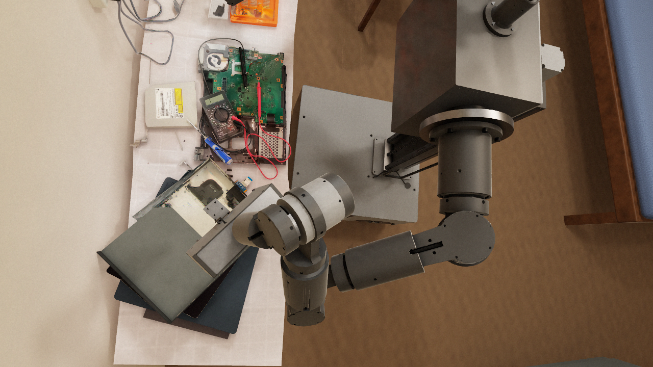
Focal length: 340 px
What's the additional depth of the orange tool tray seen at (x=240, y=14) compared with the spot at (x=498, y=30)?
Roughly 42.5cm farther from the camera.
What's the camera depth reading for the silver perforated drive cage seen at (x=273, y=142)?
About 95.7cm from the camera.
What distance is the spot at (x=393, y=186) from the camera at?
About 150.2cm.
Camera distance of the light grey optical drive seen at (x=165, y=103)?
Depth: 90.8cm.
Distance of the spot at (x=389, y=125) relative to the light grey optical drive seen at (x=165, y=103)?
I get 96.2cm.
